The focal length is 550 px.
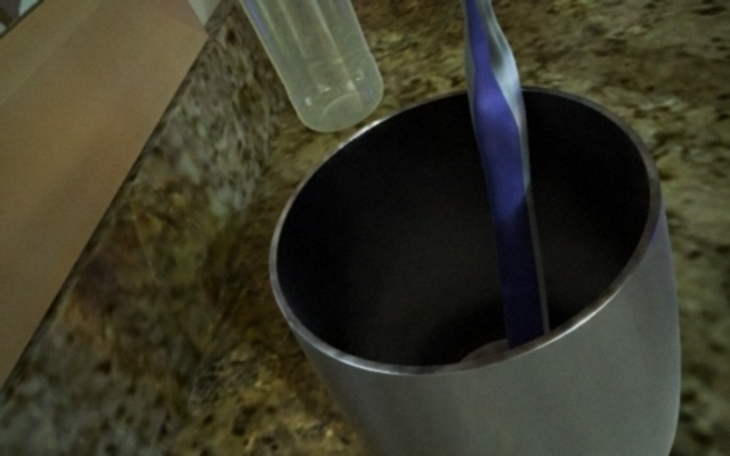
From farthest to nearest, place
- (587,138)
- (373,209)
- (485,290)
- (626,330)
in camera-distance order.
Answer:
1. (485,290)
2. (373,209)
3. (587,138)
4. (626,330)

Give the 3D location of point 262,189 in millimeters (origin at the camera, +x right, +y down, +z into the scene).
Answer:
(-63, -24, 339)

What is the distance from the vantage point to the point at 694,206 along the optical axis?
22.0 centimetres

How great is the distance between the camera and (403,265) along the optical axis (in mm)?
172

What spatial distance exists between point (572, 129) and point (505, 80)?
0.065 ft

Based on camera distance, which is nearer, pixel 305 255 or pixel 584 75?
pixel 305 255

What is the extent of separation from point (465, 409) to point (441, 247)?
8.9cm

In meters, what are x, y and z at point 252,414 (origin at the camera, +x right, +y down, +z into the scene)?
(-0.047, 0.077, 0.227)

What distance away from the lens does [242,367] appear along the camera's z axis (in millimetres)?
246

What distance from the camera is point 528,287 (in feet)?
0.454

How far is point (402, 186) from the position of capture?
0.155 meters

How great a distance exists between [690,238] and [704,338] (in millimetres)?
44

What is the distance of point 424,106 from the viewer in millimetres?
139

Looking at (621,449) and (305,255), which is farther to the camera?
(305,255)

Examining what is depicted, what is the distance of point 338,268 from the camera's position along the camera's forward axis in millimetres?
149

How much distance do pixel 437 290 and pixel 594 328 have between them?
0.104m

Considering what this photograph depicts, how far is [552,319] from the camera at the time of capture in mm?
187
